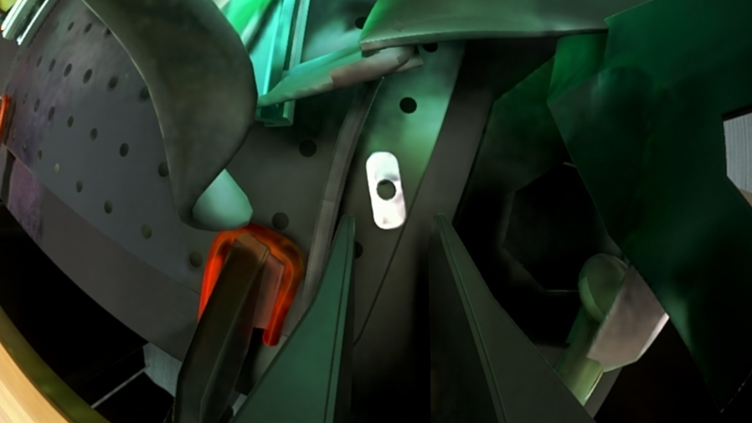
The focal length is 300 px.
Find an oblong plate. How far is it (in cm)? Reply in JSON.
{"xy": [388, 219], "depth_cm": 9.1}
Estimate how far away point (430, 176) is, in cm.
10.8
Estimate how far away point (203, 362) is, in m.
0.07
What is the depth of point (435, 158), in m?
0.11
